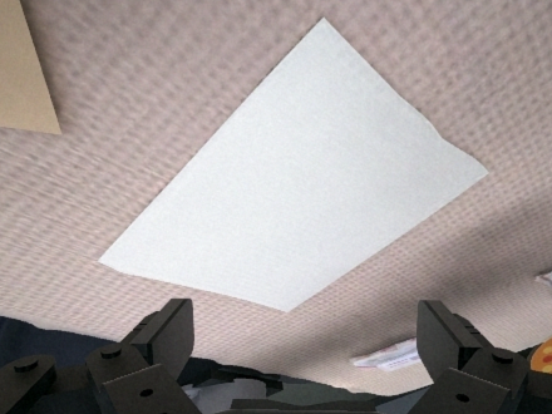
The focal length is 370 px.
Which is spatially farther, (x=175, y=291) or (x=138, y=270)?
(x=175, y=291)

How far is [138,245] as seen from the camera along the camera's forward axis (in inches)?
13.30

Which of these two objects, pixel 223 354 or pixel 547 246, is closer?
pixel 547 246

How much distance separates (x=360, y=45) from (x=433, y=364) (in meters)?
0.185

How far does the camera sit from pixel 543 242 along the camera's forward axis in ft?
1.441

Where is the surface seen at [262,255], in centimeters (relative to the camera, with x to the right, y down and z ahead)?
(-1.3, 4.9, 37.5)

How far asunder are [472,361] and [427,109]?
0.720ft

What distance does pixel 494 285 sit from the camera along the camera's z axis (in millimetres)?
510

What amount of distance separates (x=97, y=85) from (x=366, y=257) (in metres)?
0.298

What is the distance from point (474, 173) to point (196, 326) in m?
0.367

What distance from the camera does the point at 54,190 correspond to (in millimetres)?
282

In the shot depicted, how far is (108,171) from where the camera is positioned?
0.275 m

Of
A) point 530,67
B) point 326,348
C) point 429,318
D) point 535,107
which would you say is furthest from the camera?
point 326,348

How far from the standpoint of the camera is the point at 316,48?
22.2 cm

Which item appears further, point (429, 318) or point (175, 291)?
point (175, 291)

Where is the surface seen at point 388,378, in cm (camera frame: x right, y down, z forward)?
(24.2, 36.8, 78.2)

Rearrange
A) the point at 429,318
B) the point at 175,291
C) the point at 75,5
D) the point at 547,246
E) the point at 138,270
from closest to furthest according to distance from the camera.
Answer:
the point at 429,318 → the point at 75,5 → the point at 138,270 → the point at 175,291 → the point at 547,246

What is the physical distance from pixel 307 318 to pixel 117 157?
33.9cm

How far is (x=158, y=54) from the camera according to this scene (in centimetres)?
21.7

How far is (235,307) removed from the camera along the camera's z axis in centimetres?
45.4

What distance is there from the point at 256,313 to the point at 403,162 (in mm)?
274

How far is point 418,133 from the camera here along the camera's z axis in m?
0.282

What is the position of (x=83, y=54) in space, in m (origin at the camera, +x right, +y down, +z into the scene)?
(-0.107, -0.085, 0.212)
